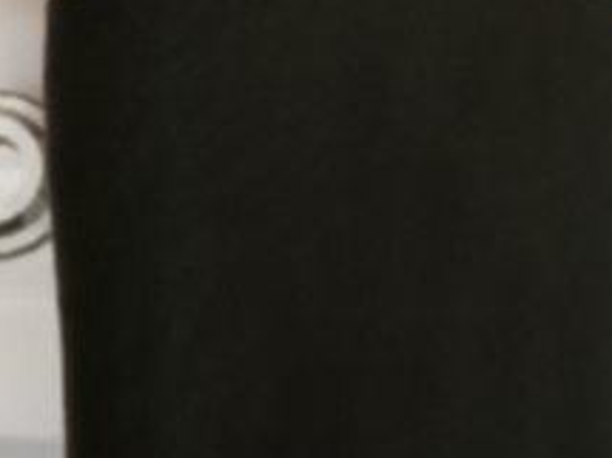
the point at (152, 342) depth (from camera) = 9.1 cm.
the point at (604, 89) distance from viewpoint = 9.2 cm.
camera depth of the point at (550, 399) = 9.0 cm.
